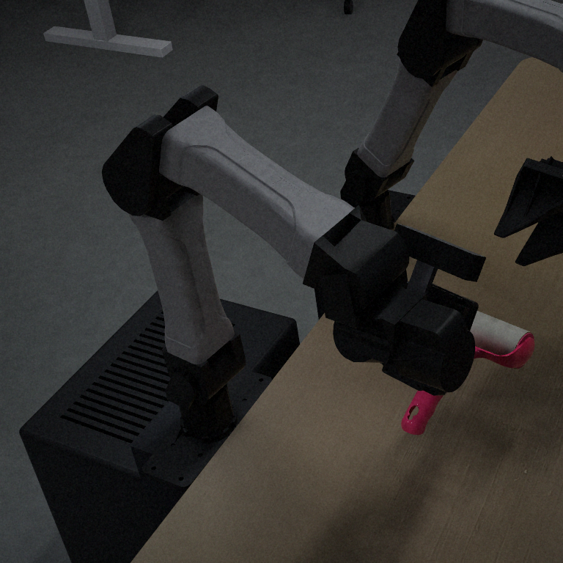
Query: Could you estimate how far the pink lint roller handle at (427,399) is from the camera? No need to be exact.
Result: Its depth is about 107 cm.
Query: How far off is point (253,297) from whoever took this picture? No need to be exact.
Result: That's 266 cm.
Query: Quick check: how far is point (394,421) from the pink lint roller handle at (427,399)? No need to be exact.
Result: Somewhere around 16 cm.
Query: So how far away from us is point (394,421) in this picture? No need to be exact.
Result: 122 cm.
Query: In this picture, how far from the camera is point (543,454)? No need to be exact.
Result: 115 cm.
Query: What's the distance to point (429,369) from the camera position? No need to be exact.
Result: 88 cm, roughly.
